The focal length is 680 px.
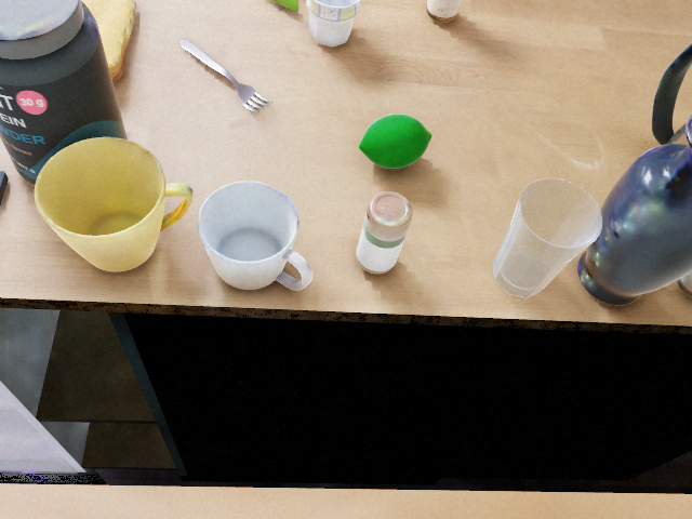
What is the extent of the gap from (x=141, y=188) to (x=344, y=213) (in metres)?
0.24

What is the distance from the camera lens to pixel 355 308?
0.77 meters

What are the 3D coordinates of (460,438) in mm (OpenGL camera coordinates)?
(213, -333, -1259)

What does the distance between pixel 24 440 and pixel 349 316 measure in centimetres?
112.2

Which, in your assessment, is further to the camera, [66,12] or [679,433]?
[679,433]

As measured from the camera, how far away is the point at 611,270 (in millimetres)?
740

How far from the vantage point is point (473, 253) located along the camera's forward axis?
0.82 meters

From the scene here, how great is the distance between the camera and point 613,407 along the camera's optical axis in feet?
3.82

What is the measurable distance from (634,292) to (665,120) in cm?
26.9

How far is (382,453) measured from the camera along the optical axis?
53.11 inches

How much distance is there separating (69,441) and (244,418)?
1.397 ft

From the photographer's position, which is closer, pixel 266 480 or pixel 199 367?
pixel 199 367

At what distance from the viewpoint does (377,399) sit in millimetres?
1063

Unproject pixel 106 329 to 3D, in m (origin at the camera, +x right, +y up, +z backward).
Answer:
(-0.434, -0.126, -1.224)

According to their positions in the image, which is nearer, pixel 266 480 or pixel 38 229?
pixel 38 229

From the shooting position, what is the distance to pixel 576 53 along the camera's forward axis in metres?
1.03

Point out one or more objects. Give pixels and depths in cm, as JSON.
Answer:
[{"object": "green lime", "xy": [395, 133], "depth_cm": 82.1}, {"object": "silver fork", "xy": [242, 90], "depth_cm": 91.1}, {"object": "spice jar", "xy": [384, 229], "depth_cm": 70.3}, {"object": "yellow mug", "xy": [106, 204], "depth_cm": 77.3}, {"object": "white mug", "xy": [247, 227], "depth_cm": 79.4}, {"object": "clear drinking glass", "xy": [530, 251], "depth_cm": 70.8}]

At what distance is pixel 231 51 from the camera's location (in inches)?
37.43
